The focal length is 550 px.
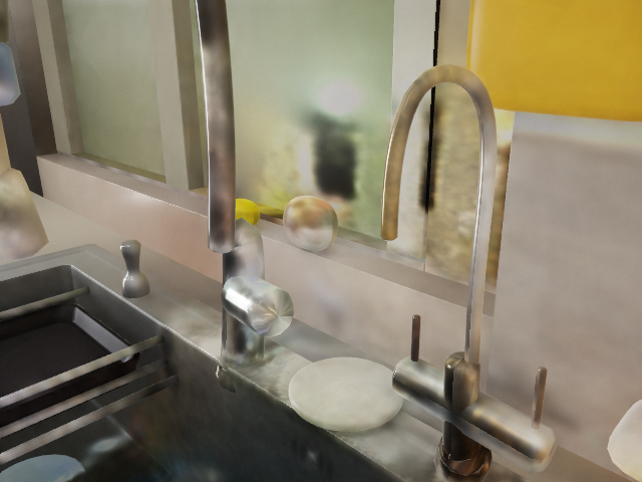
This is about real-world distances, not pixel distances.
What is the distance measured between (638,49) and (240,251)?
0.30 metres

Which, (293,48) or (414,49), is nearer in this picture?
(414,49)

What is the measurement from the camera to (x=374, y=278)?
48.7 cm

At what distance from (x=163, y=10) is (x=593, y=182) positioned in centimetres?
56.7

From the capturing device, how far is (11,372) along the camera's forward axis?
56.7 cm

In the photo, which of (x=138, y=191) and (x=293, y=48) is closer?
(x=293, y=48)

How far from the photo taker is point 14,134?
43.62 inches

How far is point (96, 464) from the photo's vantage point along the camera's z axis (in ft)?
2.18

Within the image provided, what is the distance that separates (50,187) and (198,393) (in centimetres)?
66.3

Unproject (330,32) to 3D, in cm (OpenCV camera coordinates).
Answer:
(0.9, -20.2, 53.8)

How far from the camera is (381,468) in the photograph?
1.238 ft

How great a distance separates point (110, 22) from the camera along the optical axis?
847 mm

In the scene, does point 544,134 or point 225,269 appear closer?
point 544,134

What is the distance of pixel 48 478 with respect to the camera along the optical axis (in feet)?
2.11

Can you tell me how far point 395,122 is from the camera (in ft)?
0.87

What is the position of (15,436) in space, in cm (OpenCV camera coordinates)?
(-39.3, 25.1, 71.4)

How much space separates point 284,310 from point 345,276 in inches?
3.92
